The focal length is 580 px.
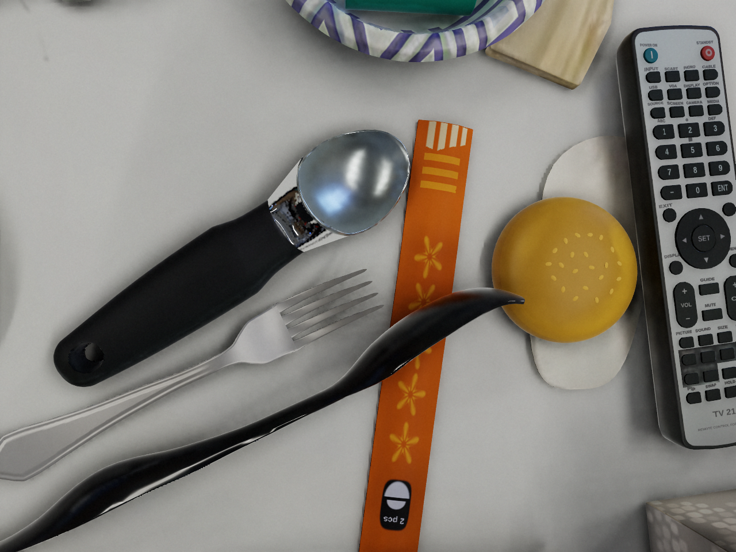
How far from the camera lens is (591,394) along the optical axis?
0.963 feet

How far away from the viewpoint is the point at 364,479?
27.9cm

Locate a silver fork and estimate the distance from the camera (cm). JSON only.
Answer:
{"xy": [64, 438], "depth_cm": 26.2}

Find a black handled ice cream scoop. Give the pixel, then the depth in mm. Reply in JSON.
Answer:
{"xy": [323, 190], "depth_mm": 268}

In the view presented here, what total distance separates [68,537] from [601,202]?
0.302 meters

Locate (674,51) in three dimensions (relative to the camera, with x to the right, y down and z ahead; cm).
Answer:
(14.9, -10.9, 28.1)

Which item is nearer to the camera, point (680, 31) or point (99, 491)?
point (99, 491)

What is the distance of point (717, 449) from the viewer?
301 mm

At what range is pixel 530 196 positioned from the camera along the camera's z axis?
29.3cm

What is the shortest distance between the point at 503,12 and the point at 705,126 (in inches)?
4.54

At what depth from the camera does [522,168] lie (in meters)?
0.293

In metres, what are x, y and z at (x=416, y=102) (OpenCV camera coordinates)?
(0.024, -0.087, 0.288)

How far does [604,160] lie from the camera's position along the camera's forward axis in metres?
0.296

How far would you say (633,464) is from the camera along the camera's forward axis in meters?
0.295

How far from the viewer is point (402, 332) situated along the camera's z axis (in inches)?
9.57

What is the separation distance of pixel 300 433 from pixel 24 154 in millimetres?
182

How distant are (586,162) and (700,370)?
0.115 metres

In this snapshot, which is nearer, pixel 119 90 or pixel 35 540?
pixel 35 540

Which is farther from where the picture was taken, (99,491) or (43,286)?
(43,286)
